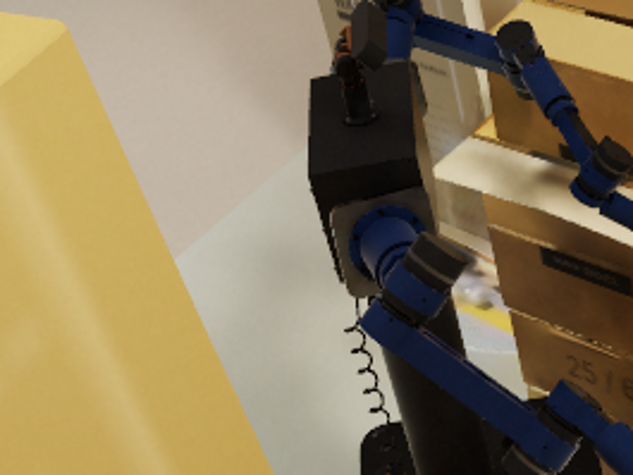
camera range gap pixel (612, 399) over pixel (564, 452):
1.2 meters
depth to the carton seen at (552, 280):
3.0 meters
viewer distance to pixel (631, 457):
1.9 meters
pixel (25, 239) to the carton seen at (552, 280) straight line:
2.1 meters
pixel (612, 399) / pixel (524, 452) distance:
1.2 meters
